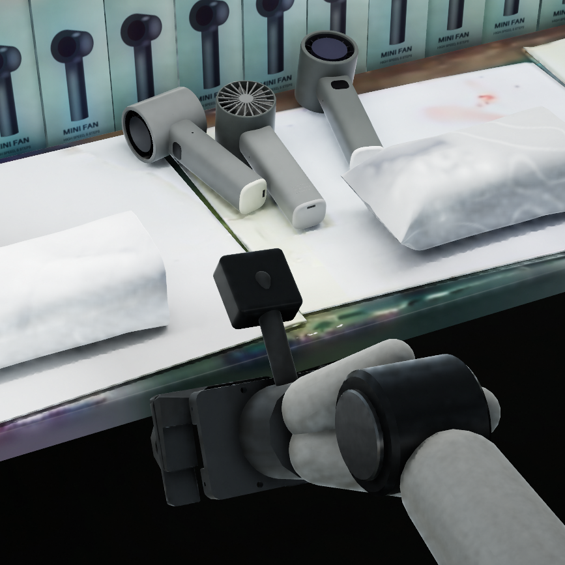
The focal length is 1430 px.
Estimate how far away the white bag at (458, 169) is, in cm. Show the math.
Physical span ≈ 9.3 cm
Edge pixels: (448, 132), (475, 234)
Apparent span = sqrt((475 - 448)^2 + (234 - 132)^2) = 106 px
Distance = focal length * physical span / apparent span = 1430 * 9.3 / 106 = 125.5 cm
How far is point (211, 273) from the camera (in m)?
1.207
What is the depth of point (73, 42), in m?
1.325
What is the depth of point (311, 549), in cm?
195.8
